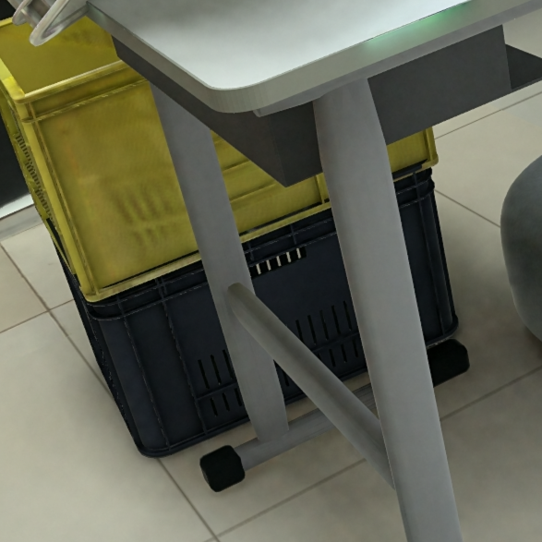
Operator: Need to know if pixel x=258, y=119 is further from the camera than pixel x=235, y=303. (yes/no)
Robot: no
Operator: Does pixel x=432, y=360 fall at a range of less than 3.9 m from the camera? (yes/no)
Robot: yes
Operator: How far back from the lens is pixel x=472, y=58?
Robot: around 1.03 m
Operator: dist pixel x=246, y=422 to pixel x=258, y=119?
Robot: around 0.91 m
